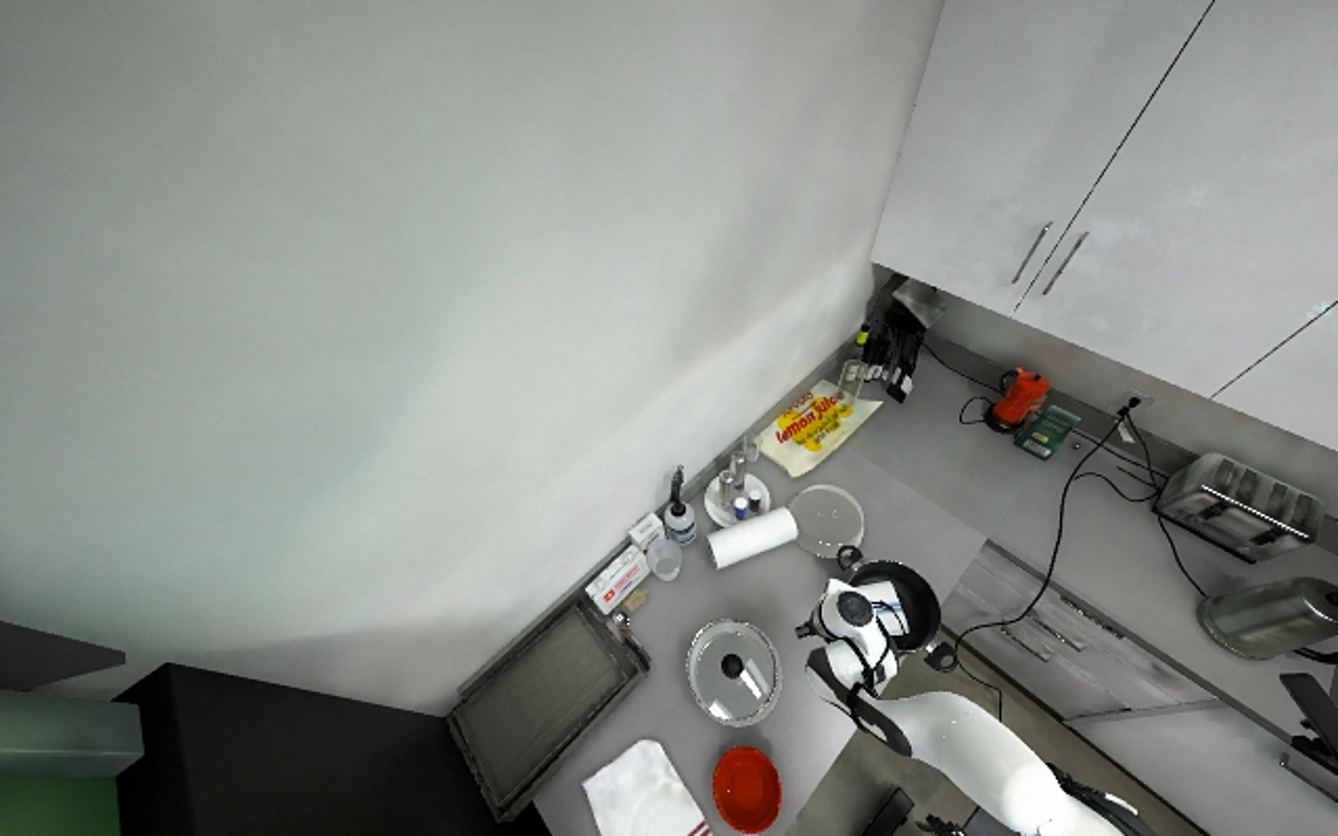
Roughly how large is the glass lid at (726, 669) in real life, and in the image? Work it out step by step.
Real size ≈ 24.8 cm
Edges: (685, 669), (777, 669)
Size in pixels = 777 − 685 = 92 px
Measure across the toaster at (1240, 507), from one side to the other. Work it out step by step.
Real size ≈ 25.2 cm
Edges: (1222, 549), (1258, 470)
Size in pixels = √((1258 − 1222)² + (549 − 470)²) = 87 px
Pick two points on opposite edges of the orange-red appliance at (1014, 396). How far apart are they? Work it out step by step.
Real size ≈ 24.5 cm
Edges: (991, 430), (1032, 372)
Size in pixels = √((1032 − 991)² + (430 − 372)²) = 71 px
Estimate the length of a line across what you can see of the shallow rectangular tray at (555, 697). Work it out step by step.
Real size ≈ 27.8 cm
Edges: (504, 668), (568, 741)
Size in pixels = √((568 − 504)² + (741 − 668)²) = 97 px
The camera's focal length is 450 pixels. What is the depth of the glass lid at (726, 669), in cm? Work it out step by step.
Distance from the camera = focal length × real size ÷ size in pixels = 450 × 24.8 ÷ 92 = 121.3 cm
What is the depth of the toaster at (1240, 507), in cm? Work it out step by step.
Distance from the camera = focal length × real size ÷ size in pixels = 450 × 25.2 ÷ 87 = 130.3 cm
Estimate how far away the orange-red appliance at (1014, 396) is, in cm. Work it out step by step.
Distance from the camera = focal length × real size ÷ size in pixels = 450 × 24.5 ÷ 71 = 155.3 cm
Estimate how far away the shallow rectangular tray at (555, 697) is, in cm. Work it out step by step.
Distance from the camera = focal length × real size ÷ size in pixels = 450 × 27.8 ÷ 97 = 129.0 cm
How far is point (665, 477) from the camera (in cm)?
143.1
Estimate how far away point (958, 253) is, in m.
1.373
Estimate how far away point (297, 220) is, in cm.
47.6
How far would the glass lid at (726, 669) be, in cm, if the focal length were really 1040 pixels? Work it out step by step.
Distance from the camera = focal length × real size ÷ size in pixels = 1040 × 24.8 ÷ 92 = 280.3 cm
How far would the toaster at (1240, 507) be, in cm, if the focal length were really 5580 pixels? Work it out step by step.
Distance from the camera = focal length × real size ÷ size in pixels = 5580 × 25.2 ÷ 87 = 1616.3 cm
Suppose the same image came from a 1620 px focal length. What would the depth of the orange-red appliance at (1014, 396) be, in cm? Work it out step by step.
Distance from the camera = focal length × real size ÷ size in pixels = 1620 × 24.5 ÷ 71 = 559.0 cm
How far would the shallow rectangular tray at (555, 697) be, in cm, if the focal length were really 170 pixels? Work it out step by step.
Distance from the camera = focal length × real size ÷ size in pixels = 170 × 27.8 ÷ 97 = 48.7 cm
